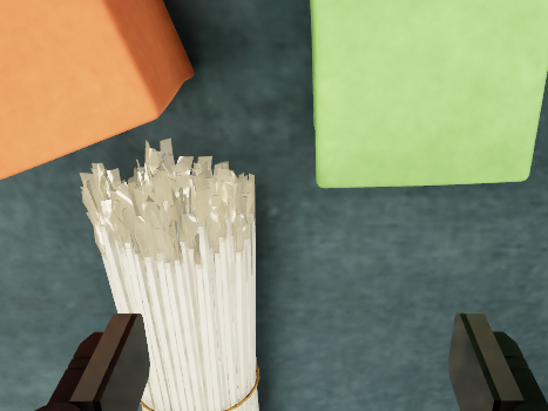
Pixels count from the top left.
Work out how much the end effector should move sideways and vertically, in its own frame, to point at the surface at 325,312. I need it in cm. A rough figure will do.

1 cm to the right and 7 cm down

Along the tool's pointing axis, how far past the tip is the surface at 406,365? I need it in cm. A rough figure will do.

11 cm

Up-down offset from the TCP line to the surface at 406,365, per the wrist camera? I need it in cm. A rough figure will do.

10 cm down

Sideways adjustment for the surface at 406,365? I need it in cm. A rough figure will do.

6 cm to the right

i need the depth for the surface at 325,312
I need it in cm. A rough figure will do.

30 cm

